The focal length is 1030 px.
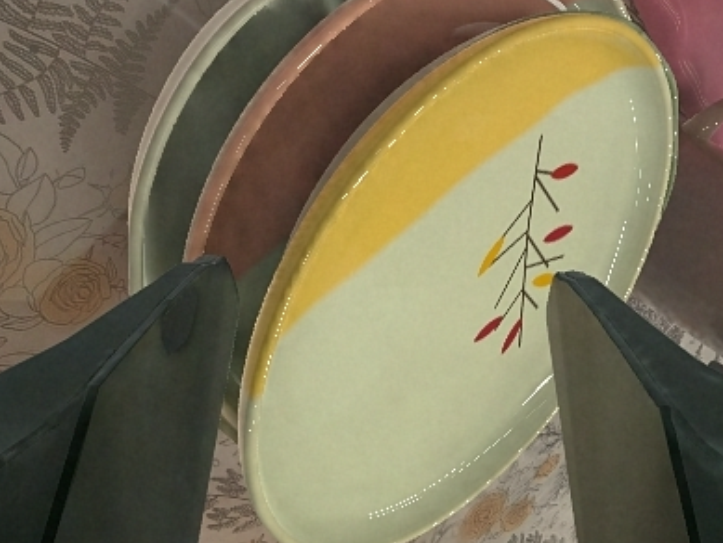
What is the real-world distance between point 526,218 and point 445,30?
0.076 m

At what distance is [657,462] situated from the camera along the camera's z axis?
0.094m

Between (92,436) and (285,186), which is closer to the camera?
(92,436)

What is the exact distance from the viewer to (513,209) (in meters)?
0.362

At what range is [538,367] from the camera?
434 millimetres

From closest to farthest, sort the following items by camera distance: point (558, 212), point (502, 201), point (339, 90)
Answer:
point (339, 90)
point (502, 201)
point (558, 212)

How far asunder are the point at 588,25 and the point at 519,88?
2.9 centimetres

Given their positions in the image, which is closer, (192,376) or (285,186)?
(192,376)

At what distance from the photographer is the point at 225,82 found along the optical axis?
0.335 metres

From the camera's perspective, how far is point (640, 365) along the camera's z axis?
0.339 feet

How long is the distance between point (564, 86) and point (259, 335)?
5.46 inches

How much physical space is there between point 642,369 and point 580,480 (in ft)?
0.107

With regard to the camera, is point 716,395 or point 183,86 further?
point 183,86

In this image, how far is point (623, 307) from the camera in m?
0.124

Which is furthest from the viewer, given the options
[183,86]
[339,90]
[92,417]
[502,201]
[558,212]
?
[558,212]

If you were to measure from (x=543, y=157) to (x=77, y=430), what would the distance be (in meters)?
0.285

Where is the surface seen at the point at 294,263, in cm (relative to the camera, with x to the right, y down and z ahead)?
(-1.8, -0.2, 27.5)

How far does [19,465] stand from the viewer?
0.080 m

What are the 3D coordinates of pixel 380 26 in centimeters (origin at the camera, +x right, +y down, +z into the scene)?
(0.6, -7.6, 31.7)

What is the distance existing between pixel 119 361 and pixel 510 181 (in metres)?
0.262

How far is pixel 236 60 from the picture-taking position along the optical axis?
1.083 feet

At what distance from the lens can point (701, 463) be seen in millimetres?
84

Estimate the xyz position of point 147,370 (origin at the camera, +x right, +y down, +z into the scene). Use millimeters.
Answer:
(-23, 11, 114)
